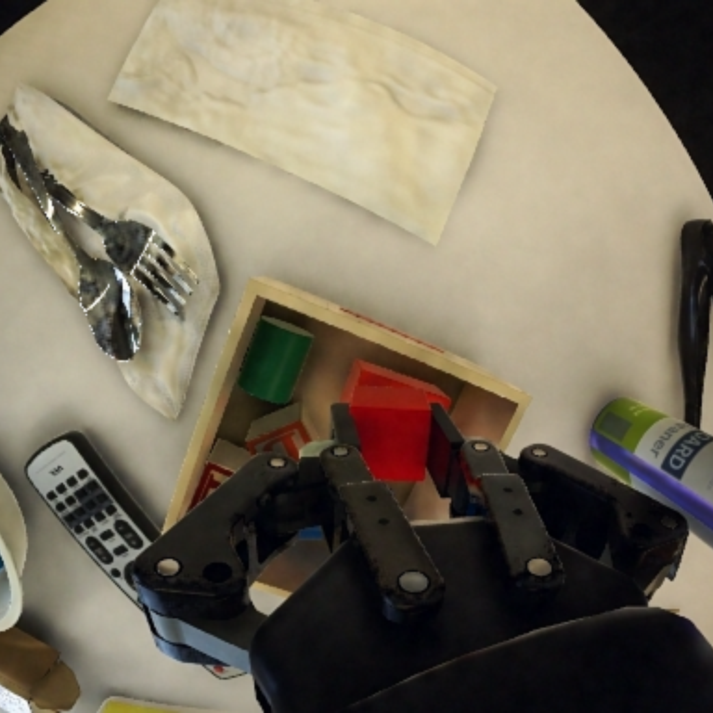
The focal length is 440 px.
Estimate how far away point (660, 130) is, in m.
0.207
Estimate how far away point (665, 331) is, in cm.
23.4
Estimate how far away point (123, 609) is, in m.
0.264
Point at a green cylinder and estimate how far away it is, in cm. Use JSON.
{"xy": [270, 342], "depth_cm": 19.8}
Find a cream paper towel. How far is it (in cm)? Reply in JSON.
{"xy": [414, 125], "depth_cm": 20.6}
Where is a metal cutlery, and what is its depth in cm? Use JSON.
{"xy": [112, 288], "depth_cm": 21.7}
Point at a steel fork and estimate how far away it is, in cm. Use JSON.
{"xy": [130, 236], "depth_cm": 21.1}
